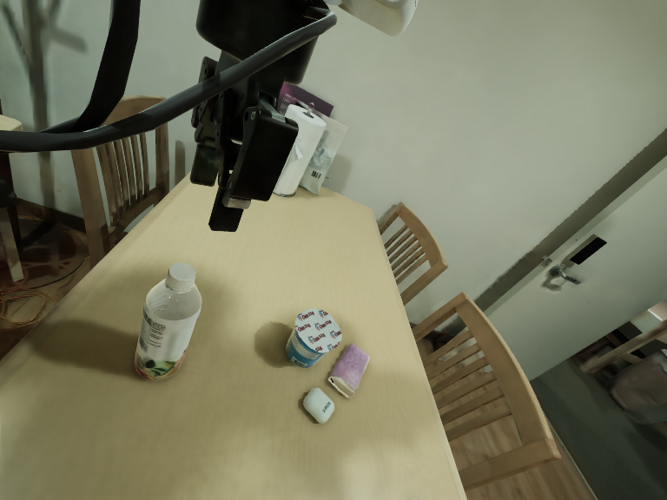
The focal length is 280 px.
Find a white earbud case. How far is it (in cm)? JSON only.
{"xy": [315, 399], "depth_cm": 50.0}
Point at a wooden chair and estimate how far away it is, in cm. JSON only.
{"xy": [496, 347], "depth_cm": 80.0}
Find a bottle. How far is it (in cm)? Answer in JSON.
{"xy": [166, 320], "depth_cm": 34.6}
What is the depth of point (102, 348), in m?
0.43
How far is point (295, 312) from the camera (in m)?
0.66
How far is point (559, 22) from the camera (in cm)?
103.5
